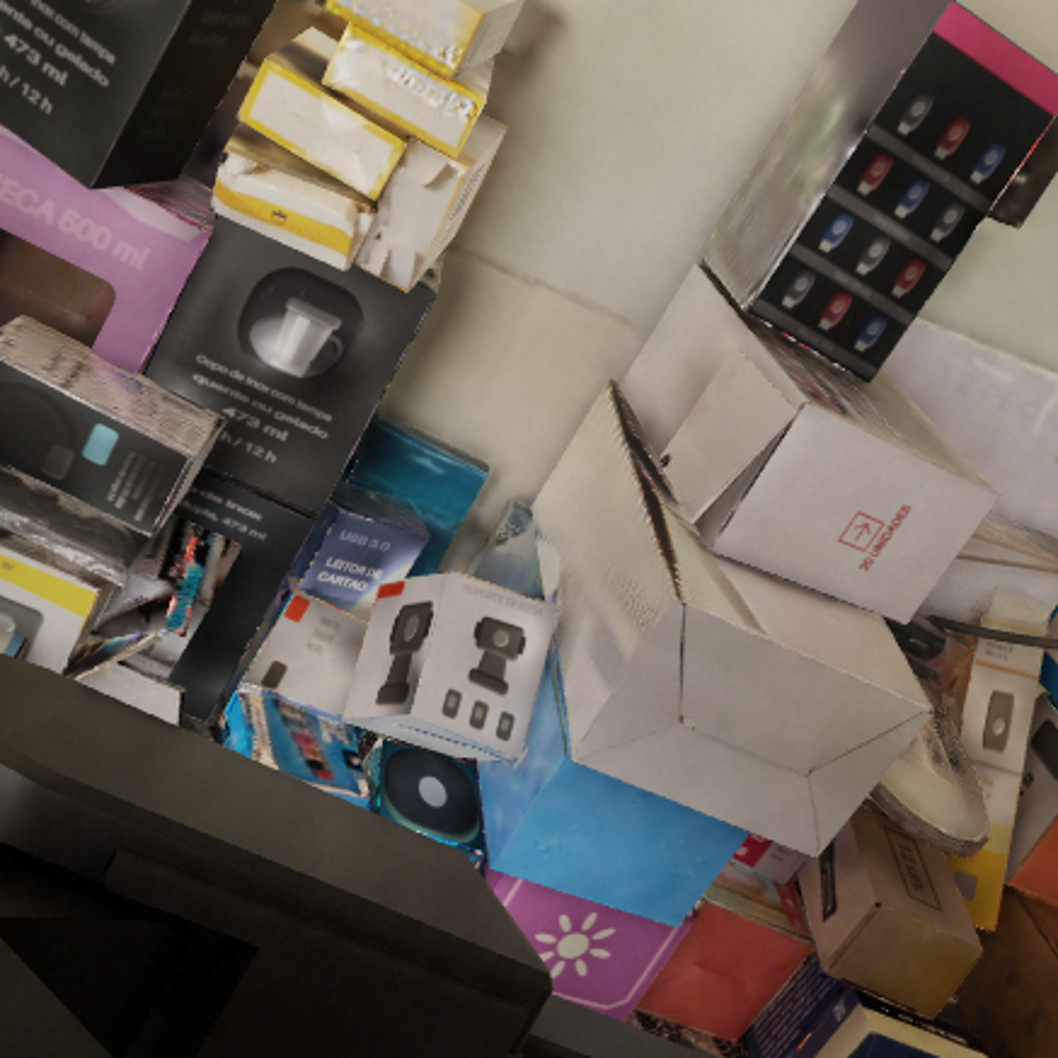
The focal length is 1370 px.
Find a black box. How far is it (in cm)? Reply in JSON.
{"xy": [923, 88], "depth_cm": 75.0}
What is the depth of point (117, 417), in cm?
71.6
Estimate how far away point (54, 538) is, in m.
0.705
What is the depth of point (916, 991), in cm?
82.8
